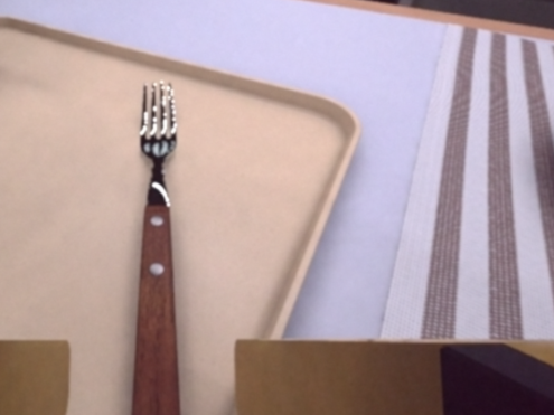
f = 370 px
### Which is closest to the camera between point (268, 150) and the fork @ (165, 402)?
Of point (268, 150) and the fork @ (165, 402), nearest the camera position is the fork @ (165, 402).

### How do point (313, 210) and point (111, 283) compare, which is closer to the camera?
Between point (313, 210) and point (111, 283), the one closer to the camera is point (111, 283).

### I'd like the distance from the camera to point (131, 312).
In camera coordinates, point (131, 312) has a depth of 15 centimetres.

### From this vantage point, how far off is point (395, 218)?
Point (395, 218) has a depth from the camera of 22 centimetres.

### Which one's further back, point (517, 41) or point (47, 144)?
Comparing how far point (517, 41) and point (47, 144) are from the camera, the farther is point (517, 41).

